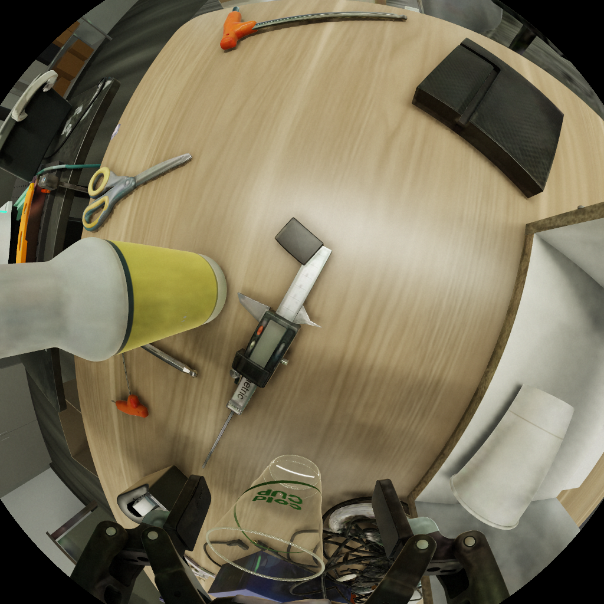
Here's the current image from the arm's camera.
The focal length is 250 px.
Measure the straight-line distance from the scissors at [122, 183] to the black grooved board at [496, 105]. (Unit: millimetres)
410 mm.

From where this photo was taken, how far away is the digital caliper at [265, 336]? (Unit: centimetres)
19.7 cm.

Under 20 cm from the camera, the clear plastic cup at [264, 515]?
Yes.

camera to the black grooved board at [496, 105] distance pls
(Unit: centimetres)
12.9 cm.

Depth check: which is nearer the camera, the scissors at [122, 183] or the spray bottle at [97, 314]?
The spray bottle.

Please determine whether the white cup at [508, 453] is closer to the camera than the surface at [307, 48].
Yes.

